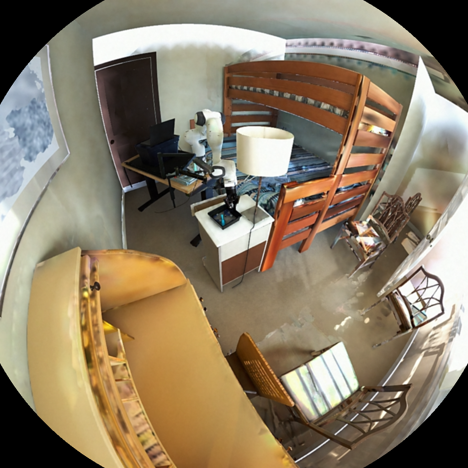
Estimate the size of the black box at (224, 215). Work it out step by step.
Actual size ≈ 17.1 cm
Opposite edges: (214, 222), (235, 209)
Apparent size = sqrt((235 - 214)^2 + (222 - 209)^2) = 25 px
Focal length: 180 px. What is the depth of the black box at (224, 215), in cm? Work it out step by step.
Depth = focal length * actual size / apparent size = 180 * 17.1 / 25 = 123.1 cm
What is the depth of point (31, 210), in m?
0.394
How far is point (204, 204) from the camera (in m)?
1.527
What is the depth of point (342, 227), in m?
1.775
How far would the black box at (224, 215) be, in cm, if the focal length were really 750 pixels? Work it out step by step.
Depth = focal length * actual size / apparent size = 750 * 17.1 / 25 = 513.0 cm
